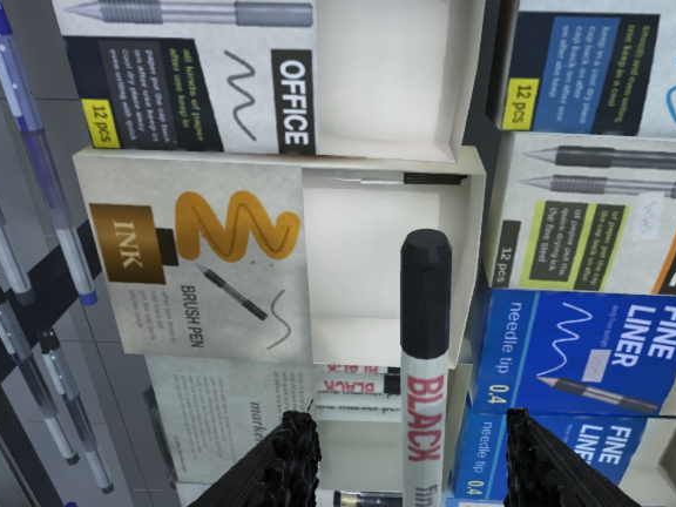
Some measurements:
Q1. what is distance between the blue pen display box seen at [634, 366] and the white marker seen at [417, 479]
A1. Around 0.167m, point to point.

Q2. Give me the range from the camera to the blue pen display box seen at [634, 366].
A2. Around 0.233m.

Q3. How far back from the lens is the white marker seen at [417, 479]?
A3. The depth is 0.121m.

